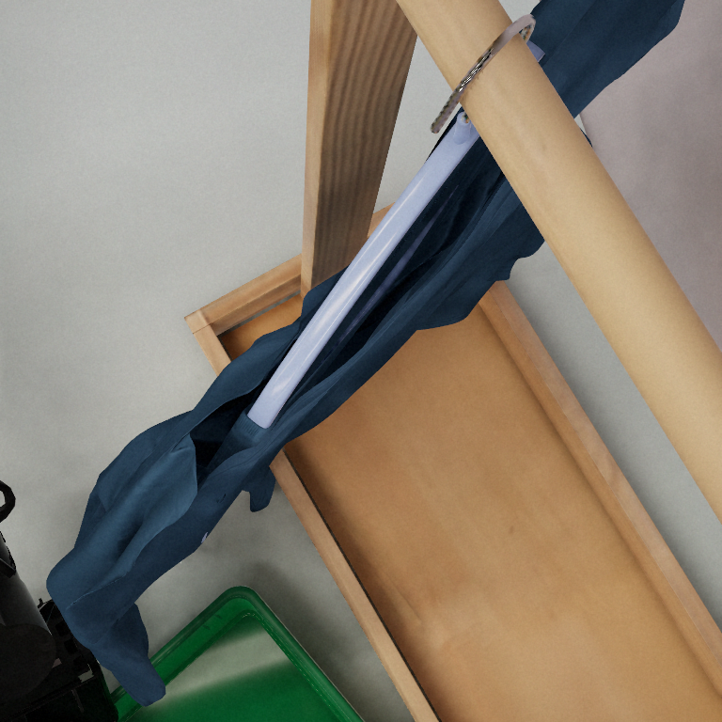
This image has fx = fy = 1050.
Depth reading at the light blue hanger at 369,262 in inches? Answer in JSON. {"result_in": 16.3}
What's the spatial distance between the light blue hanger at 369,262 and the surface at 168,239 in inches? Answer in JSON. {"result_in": 20.5}
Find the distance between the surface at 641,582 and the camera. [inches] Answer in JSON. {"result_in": 34.2}
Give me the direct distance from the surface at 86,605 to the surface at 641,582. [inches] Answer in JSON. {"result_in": 21.2}
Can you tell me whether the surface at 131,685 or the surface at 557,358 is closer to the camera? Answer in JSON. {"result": "surface at 131,685"}
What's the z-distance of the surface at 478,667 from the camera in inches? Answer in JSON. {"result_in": 33.6}
